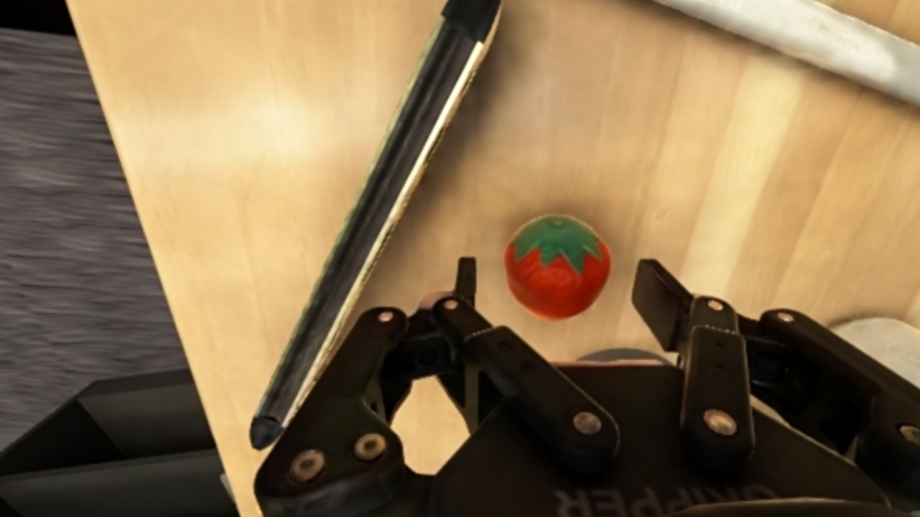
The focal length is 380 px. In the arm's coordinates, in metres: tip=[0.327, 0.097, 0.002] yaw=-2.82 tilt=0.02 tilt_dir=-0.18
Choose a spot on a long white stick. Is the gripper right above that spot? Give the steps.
Long white stick: pixel (861, 56)
Spot straight below the gripper: (545, 254)
Gap right in the picture ~ 0.111 m
Gap up in the picture ~ 0.087 m
Picture right, in the arm's axes = (cos(yaw), sin(yaw)) = (cos(-2.82), sin(-2.82)) = (-0.949, -0.316)
Picture up, in the arm's axes = (-sin(yaw), cos(yaw)) = (0.316, -0.949)
Move = gap right * picture right + gap up * picture up = 0.111 * (-0.949, -0.316) + 0.087 * (0.316, -0.949) = (-0.078, -0.118) m
Goal = tip + move = (0.327, 0.097) + (-0.078, -0.118) = (0.249, -0.021) m
Distance to move = sqrt((-0.078)**2 + (-0.118)**2) = 0.141 m
Lined up (within 0.02 m)? 0.141 >= 0.02, so no
